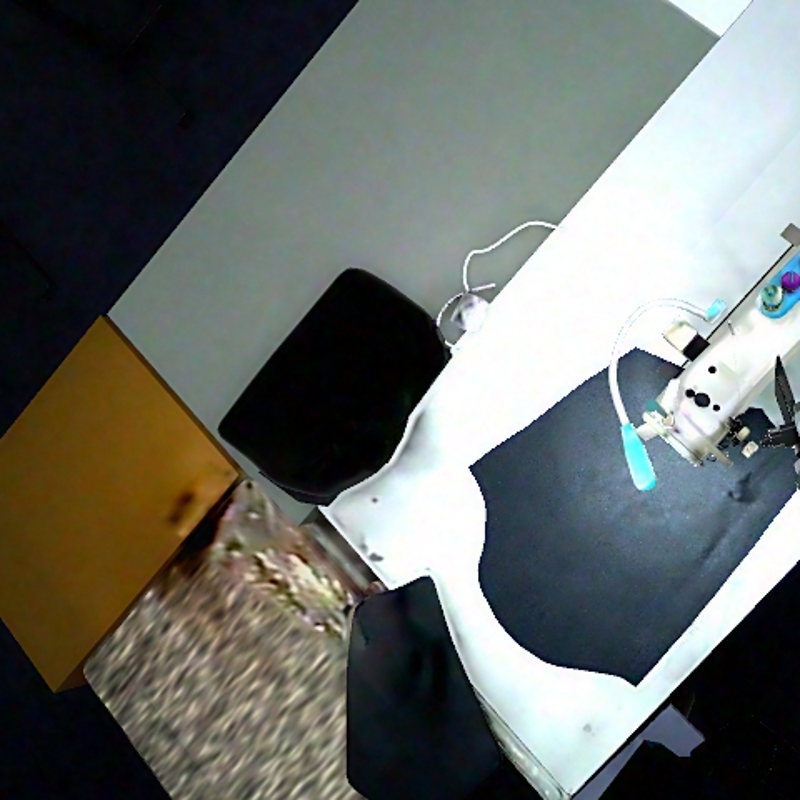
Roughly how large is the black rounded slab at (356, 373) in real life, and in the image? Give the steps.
Physical size ≈ 35.0 cm
Edges: (271, 481), (414, 302)
Apparent size = √((414 − 271)² + (481 − 302)²) = 229 px
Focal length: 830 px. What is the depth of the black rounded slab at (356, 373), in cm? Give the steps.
Depth = focal length × physical size / apparent size = 830 × 35.0 / 229 = 126.9 cm
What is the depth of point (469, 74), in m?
1.335
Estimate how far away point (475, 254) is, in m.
1.295
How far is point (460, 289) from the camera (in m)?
1.295
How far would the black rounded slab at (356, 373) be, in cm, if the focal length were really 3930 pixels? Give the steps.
Depth = focal length × physical size / apparent size = 3930 × 35.0 / 229 = 600.7 cm
